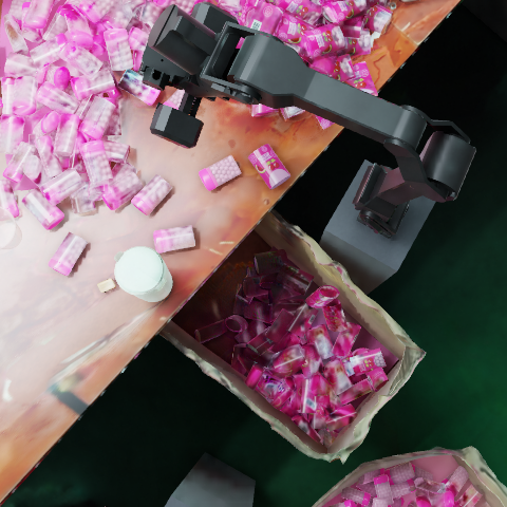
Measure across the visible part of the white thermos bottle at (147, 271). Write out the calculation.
Physical size ≈ 7.0 cm
Edges: (119, 286), (164, 263)
Apparent size = √((164 − 119)² + (286 − 263)²) = 51 px
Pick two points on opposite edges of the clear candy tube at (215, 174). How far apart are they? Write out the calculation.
Physical size ≈ 6.3 cm
Edges: (202, 182), (236, 163)
Apparent size = √((236 − 202)² + (182 − 163)²) = 39 px
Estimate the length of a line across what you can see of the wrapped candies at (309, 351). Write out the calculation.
Physical size ≈ 34.5 cm
Edges: (236, 293), (366, 396)
Apparent size = √((366 − 236)² + (396 − 293)²) = 166 px
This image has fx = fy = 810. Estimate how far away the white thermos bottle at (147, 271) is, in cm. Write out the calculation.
Distance from the camera = focal length × physical size / apparent size = 810 × 7.0 / 51 = 111.2 cm
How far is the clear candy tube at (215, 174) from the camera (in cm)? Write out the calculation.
Distance from the camera = focal length × physical size / apparent size = 810 × 6.3 / 39 = 130.8 cm
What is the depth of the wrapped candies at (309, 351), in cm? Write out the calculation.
Distance from the camera = focal length × physical size / apparent size = 810 × 34.5 / 166 = 168.3 cm
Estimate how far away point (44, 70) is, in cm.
131.6
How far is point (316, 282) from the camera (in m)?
1.70
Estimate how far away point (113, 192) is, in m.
1.30
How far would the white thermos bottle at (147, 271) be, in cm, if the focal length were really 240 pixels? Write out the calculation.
Distance from the camera = focal length × physical size / apparent size = 240 × 7.0 / 51 = 32.9 cm
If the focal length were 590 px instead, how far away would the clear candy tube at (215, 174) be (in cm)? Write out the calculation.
Distance from the camera = focal length × physical size / apparent size = 590 × 6.3 / 39 = 95.3 cm
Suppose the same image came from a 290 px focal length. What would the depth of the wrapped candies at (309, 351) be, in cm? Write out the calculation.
Distance from the camera = focal length × physical size / apparent size = 290 × 34.5 / 166 = 60.3 cm
